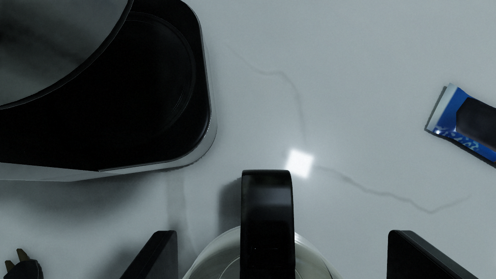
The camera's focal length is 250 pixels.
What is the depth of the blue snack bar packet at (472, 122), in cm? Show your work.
Physical size ~ 4.2 cm
Edge pixels: (462, 143), (482, 102)
Size in the image = sqrt((482 - 462)**2 + (143 - 102)**2) = 46 px
Distance = focal length * physical size / size in the image = 250 * 4.2 / 46 = 22.8 cm
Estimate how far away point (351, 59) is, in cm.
24.4
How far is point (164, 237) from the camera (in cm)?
6.8
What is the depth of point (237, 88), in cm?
24.0
